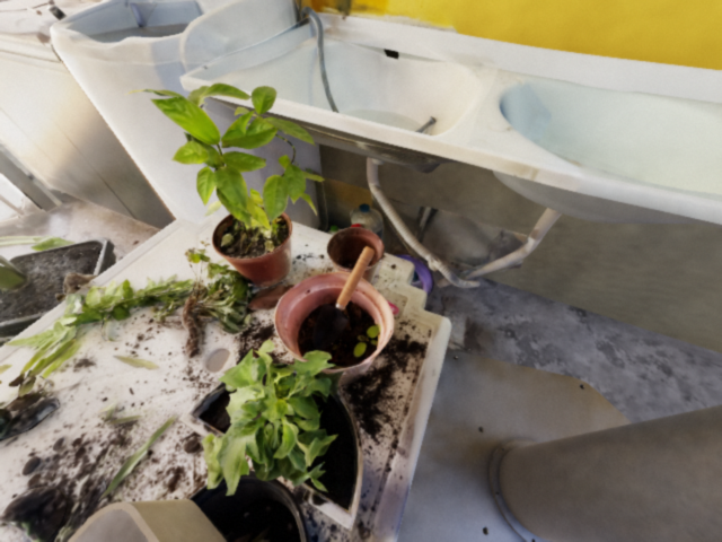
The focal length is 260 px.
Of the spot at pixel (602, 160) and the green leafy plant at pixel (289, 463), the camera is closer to the green leafy plant at pixel (289, 463).
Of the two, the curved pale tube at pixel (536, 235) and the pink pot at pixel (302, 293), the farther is the curved pale tube.
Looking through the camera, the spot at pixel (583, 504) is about 14.5 inches away.
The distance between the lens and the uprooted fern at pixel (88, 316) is 18.4 inches.
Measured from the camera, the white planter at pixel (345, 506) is 10.2 inches away.
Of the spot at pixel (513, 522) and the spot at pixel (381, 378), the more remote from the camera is the spot at pixel (513, 522).
